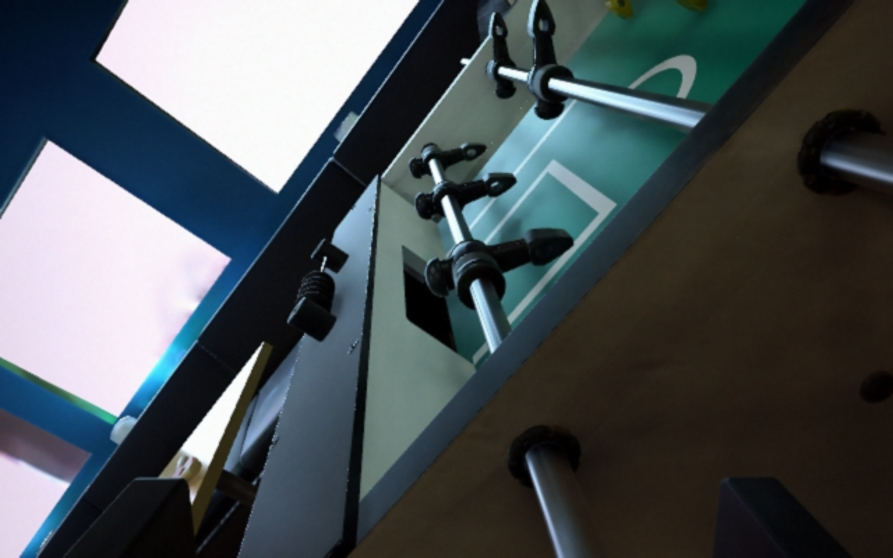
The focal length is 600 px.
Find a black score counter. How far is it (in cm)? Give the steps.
Position in the image: (316, 317)
Opposite edges: (294, 308), (330, 331)
Size in the image = √((330 - 294)² + (331 - 308)²) = 43 px
Physical size ≈ 3.5 cm
Distance from the camera = focal length × physical size / size in the image = 600 × 3.5 / 43 = 48.8 cm
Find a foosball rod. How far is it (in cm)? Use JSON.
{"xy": [463, 272], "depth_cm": 39.4}
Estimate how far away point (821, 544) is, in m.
0.07
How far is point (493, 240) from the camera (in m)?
0.68
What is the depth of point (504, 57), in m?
0.79
